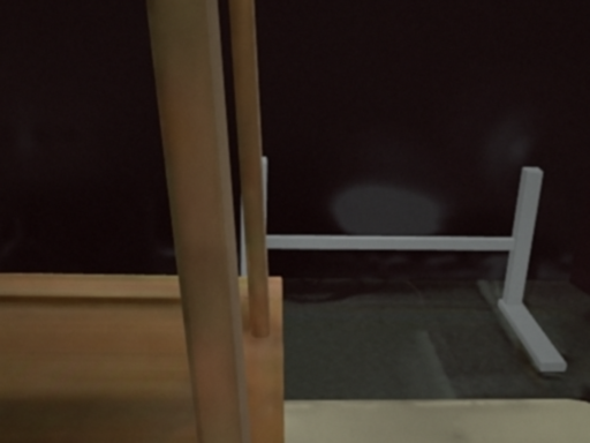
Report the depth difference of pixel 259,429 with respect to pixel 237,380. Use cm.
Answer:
Approximately 10.7cm.
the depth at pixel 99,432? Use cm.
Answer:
Approximately 21.8cm.
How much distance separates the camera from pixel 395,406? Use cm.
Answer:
Approximately 58.6cm.
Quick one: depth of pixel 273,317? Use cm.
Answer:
Approximately 28.0cm.
